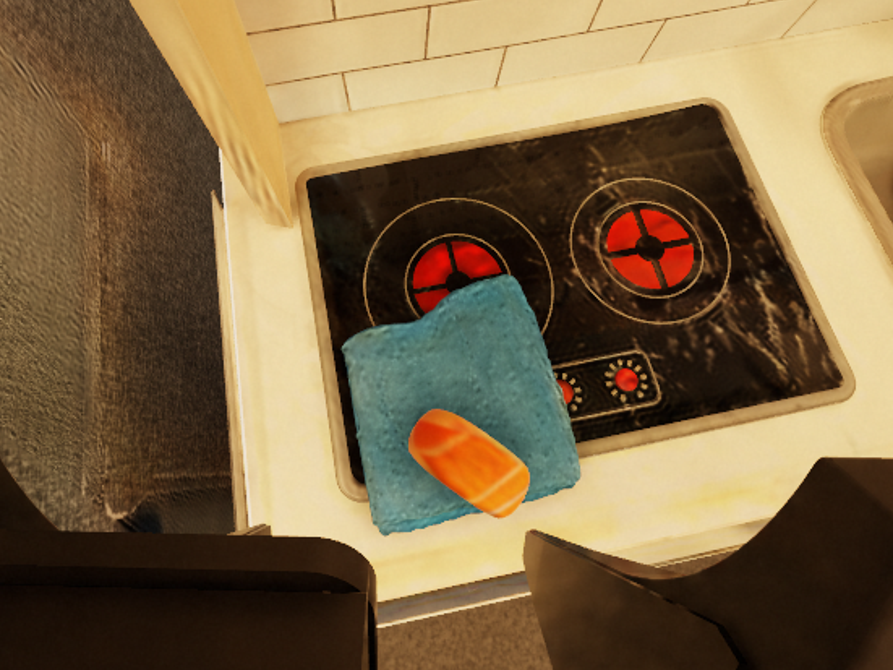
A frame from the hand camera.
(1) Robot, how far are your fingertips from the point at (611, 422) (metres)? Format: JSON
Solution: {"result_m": 0.161}
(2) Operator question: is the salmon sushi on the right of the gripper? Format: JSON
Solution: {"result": true}
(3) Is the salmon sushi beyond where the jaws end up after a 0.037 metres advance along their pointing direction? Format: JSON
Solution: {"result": true}
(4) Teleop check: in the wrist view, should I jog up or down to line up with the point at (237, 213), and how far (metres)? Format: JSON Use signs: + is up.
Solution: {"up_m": 0.046}
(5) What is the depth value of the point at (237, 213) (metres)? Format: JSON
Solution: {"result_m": 0.309}
